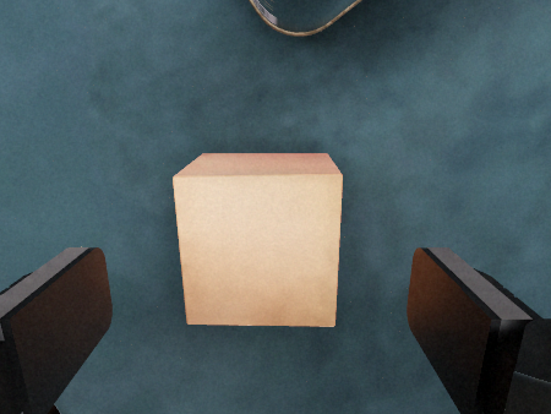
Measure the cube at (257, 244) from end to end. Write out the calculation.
Physical size: about 6.3 cm
Edge pixels: (257, 153), (257, 325)
Size in pixels = 325 - 153 = 172 px
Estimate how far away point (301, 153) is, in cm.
16.5
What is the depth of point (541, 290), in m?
0.187
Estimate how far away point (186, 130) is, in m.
0.164
